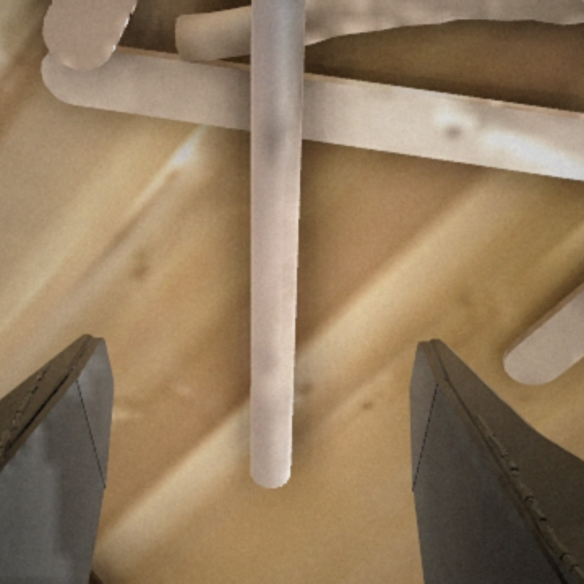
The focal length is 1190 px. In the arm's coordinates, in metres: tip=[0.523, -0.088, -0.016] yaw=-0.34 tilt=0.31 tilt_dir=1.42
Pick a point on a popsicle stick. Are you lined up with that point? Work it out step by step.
Popsicle stick: pixel (430, 125)
Where the gripper would land: (277, 199)
Offset right in the image ≈ 0.021 m
Offset up in the image ≈ 0.009 m
Image right, in the arm's axes = (cos(yaw), sin(yaw)) = (cos(-0.34), sin(-0.34)) = (0.943, -0.333)
Image up, in the arm's axes = (-sin(yaw), cos(yaw)) = (0.333, 0.943)
Move = offset right × image right + offset up × image up = 0.021 × (0.943, -0.333) + 0.009 × (0.333, 0.943) = (0.023, 0.001) m
Target = tip + move = (0.523, -0.088) + (0.023, 0.001) = (0.546, -0.087) m
Distance to move = √(0.023² + 0.001²) = 0.023 m
Lined up (within 0.02 m)? 0.023 ≥ 0.02, so no
